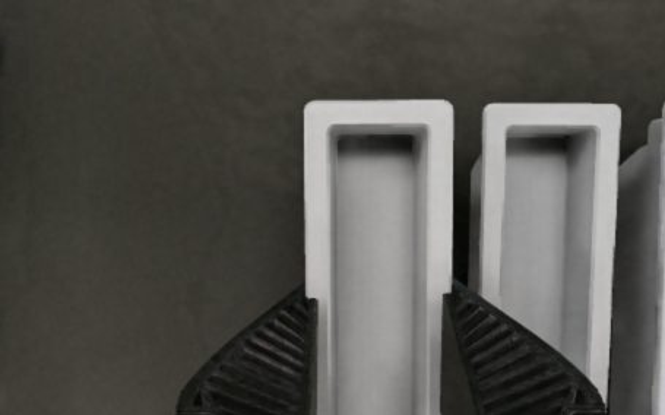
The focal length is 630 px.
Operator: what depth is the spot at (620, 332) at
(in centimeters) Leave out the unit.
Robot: 19.4
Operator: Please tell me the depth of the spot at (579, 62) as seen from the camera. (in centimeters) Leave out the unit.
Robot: 19.3
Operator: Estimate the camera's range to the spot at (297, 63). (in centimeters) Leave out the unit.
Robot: 19.4
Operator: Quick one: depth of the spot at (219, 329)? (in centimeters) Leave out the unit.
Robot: 20.3
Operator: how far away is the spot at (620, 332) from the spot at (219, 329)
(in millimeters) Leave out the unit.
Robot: 125
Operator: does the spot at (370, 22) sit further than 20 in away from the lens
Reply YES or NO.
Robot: NO
